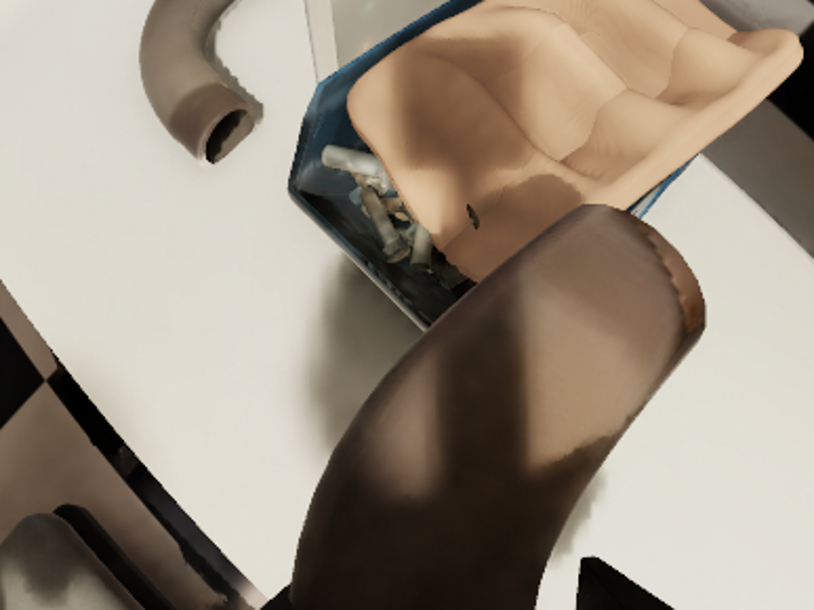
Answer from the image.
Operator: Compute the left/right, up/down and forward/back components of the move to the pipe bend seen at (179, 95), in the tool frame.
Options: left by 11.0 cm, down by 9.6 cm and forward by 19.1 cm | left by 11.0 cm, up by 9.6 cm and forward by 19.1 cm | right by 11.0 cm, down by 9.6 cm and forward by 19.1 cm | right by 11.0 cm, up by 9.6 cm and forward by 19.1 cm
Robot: left by 11.0 cm, up by 9.6 cm and forward by 19.1 cm
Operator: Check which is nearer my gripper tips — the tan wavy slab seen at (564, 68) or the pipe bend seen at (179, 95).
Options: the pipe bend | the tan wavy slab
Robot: the tan wavy slab
